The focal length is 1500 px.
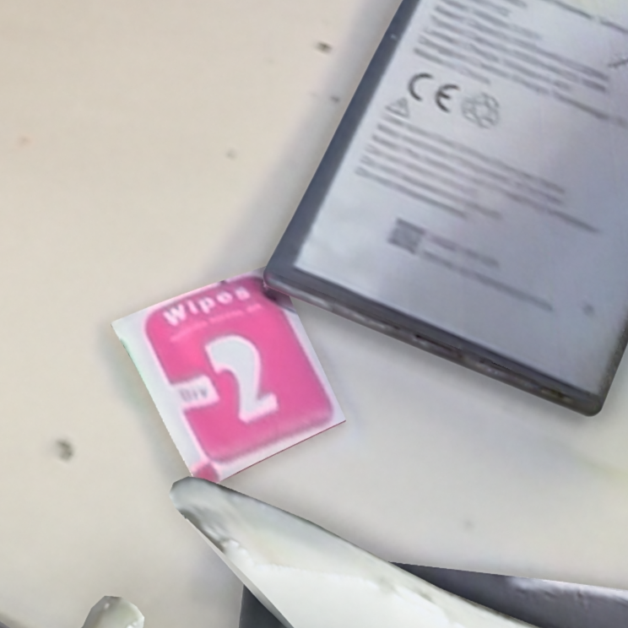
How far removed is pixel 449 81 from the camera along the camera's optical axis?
0.928ft

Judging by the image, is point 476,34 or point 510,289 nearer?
point 510,289

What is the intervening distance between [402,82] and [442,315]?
0.157ft

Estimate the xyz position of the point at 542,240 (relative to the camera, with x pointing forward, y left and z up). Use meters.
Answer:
(0.271, -0.041, 0.013)

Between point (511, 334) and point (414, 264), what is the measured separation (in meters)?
0.021

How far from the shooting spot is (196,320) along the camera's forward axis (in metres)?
0.264

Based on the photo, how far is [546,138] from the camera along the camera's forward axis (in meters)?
0.280

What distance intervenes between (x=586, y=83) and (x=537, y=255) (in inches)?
1.51

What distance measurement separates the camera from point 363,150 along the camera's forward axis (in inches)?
10.84

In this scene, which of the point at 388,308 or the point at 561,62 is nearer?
the point at 388,308

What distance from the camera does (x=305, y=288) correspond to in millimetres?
263

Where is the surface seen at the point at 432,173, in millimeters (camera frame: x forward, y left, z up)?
(275, -22, 26)

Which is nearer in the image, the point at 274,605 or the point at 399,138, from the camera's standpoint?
the point at 274,605

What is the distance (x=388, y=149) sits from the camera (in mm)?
276

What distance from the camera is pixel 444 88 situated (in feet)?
0.926

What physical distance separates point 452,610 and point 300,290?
6.4 cm

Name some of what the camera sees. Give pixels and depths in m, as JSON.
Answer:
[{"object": "pink wipe packet", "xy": [193, 353], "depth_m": 0.261}, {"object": "silver battery", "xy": [510, 229], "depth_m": 0.271}]

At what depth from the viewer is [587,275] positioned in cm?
26.9
